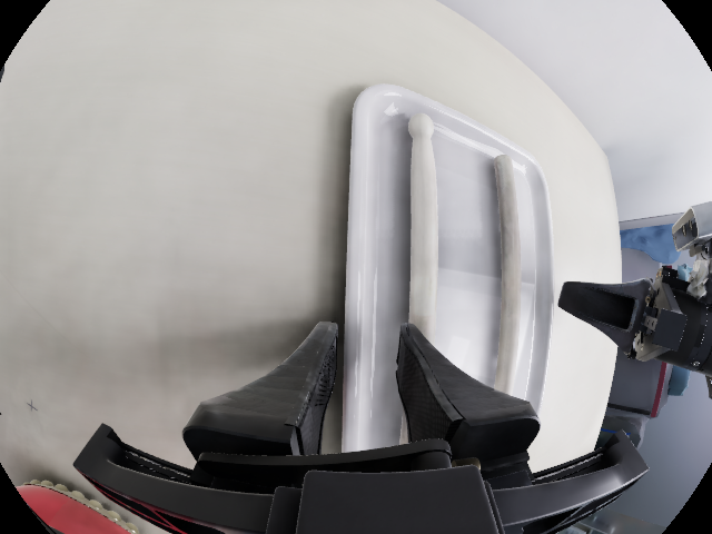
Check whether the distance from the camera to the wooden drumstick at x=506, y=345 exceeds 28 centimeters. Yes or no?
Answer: no
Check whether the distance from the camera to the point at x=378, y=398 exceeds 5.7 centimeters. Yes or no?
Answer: yes
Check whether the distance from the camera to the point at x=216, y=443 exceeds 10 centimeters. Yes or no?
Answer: no
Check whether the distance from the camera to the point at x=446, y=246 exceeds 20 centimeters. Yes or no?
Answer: no
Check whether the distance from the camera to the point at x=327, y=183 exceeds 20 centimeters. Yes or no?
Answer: no
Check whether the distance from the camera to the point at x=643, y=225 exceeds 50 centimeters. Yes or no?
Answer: yes
